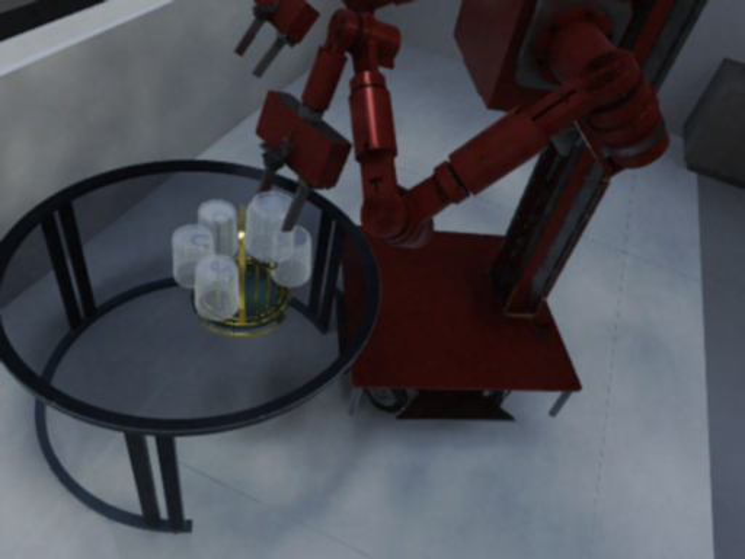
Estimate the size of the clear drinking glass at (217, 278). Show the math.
Actual span ≈ 11.6 cm
Opposite edges: (217, 255), (217, 319)
Apparent span = 319 - 255 = 64 px
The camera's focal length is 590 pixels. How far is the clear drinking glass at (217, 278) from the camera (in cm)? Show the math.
Distance from the camera = focal length × actual span / apparent span = 590 × 11.6 / 64 = 106.9 cm
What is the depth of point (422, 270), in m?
1.618
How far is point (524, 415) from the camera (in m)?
1.653
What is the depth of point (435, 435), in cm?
155.6
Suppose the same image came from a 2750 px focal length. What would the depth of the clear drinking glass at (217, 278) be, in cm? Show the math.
Distance from the camera = focal length × actual span / apparent span = 2750 × 11.6 / 64 = 498.4 cm
